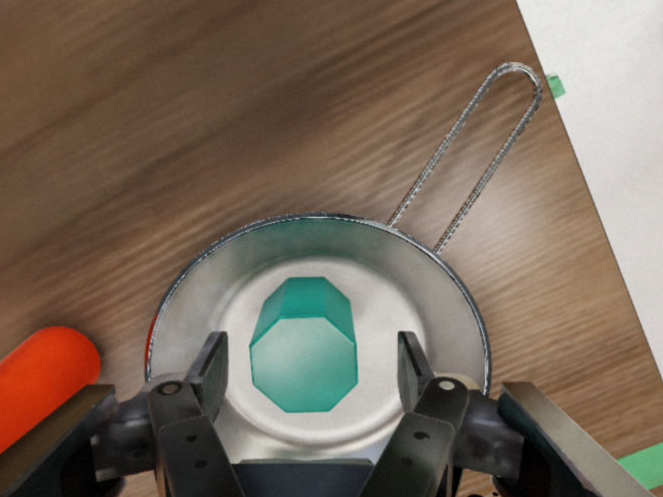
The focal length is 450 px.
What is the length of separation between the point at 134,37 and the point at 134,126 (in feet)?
0.107

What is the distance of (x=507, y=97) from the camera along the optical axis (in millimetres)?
174

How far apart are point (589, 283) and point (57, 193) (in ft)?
0.744

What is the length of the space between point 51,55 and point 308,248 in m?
0.123

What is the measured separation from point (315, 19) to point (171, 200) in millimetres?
91

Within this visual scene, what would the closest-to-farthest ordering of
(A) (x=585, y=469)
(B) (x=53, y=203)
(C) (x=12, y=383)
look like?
(A) (x=585, y=469), (C) (x=12, y=383), (B) (x=53, y=203)

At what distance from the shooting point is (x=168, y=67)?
0.168 meters

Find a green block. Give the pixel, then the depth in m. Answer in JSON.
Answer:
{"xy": [316, 336], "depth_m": 0.154}

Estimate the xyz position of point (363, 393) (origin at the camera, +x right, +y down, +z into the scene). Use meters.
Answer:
(0.014, 0.066, 0.207)

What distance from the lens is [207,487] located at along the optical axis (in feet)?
0.278

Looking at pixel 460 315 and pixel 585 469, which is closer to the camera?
pixel 585 469

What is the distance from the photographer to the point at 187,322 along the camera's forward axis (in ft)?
0.598

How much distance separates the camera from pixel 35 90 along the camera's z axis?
17.0 cm

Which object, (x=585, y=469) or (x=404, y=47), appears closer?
(x=585, y=469)

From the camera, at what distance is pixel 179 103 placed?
0.172m

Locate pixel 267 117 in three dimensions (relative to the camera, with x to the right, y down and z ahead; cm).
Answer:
(-2.5, -5.1, 17.4)

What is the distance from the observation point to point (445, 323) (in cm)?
18.6

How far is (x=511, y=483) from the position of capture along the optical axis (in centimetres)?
12.2
